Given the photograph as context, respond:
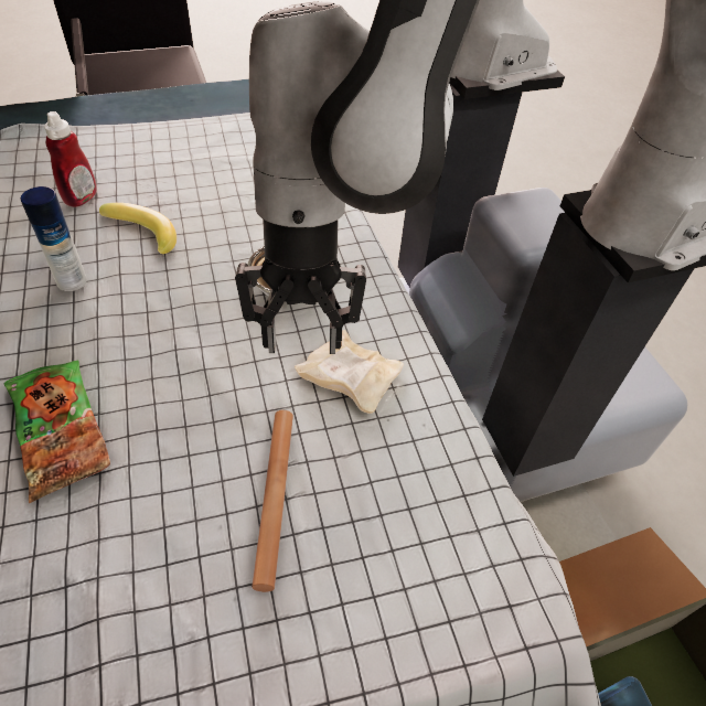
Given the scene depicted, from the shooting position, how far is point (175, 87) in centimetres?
146.6

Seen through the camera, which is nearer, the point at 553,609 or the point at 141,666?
the point at 141,666

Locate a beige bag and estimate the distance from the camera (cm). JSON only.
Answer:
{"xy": [363, 368], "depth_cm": 88.3}

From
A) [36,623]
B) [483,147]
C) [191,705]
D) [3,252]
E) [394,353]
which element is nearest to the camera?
[191,705]

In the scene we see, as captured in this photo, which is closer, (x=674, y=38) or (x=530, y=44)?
(x=674, y=38)

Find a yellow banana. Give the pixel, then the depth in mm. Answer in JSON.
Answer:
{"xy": [114, 211], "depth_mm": 1103}

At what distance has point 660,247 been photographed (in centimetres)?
77.6

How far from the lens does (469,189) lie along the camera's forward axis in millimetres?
1273

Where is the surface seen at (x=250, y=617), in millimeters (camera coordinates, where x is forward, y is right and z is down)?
(680, -115, 297)

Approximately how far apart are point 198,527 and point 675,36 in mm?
779

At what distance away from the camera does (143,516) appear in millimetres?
750

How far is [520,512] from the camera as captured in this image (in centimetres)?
78.2

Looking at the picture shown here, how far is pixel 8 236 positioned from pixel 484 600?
3.240 ft

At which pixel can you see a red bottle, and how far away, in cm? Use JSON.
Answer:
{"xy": [73, 173], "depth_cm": 109.2}

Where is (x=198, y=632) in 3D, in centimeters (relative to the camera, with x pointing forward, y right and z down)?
(66.5, -17.0, 30.7)

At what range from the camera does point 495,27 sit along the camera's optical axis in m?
1.032

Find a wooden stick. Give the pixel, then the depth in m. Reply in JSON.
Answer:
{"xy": [270, 496], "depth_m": 0.748}

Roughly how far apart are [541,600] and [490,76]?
87.5 cm

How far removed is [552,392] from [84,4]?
1.918 m

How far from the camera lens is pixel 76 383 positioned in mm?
851

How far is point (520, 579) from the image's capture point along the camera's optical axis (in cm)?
72.3
